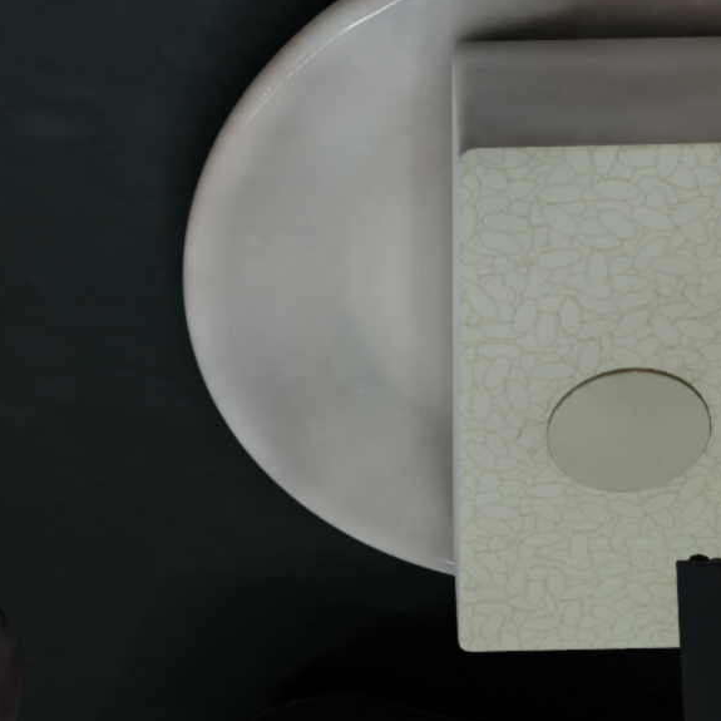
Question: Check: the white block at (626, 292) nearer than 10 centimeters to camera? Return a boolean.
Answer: false

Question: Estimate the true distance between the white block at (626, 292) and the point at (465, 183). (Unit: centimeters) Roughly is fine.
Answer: 2 centimeters

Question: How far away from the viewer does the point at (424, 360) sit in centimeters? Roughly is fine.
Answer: 22 centimeters

